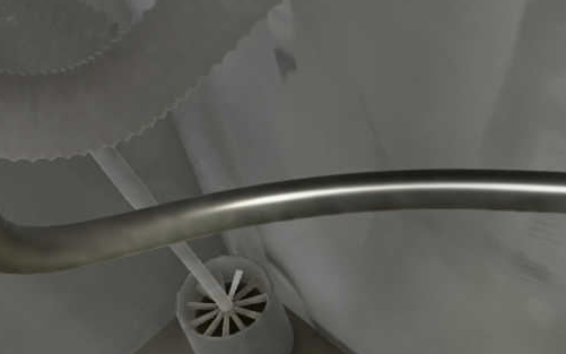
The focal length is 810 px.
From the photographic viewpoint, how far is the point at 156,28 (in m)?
0.370

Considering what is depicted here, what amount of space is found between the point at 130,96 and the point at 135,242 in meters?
0.166

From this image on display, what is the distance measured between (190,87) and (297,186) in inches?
6.63

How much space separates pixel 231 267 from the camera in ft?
2.668

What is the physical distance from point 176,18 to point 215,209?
0.163 metres

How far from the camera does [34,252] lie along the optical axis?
0.642ft

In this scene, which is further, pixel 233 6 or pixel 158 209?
pixel 233 6

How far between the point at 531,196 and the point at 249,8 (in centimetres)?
19.8

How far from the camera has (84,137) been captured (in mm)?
382

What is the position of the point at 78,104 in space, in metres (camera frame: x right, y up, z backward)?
(-0.092, 0.033, -0.377)

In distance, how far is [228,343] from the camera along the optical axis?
748mm

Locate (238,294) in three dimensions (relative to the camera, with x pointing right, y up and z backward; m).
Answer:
(-0.041, -0.113, -0.784)

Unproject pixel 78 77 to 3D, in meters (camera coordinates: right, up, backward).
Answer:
(-0.093, 0.045, -0.382)

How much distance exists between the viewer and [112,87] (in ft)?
1.229

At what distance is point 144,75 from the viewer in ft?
1.226

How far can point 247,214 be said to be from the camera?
0.231m

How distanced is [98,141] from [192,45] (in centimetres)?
6.4

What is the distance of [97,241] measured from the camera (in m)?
0.214

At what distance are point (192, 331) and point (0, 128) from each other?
1.363 feet
